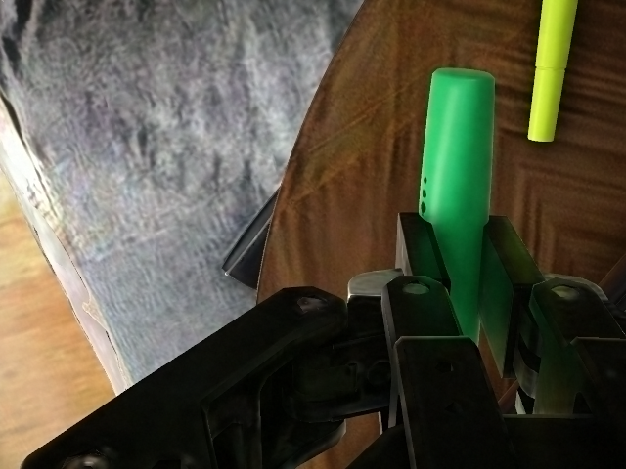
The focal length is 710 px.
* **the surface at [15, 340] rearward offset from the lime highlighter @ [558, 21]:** 110cm.
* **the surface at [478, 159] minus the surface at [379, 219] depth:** -10cm.
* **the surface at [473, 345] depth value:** 10cm.
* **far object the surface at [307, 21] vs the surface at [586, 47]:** The surface at [307, 21].
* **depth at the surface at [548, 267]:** 25cm.
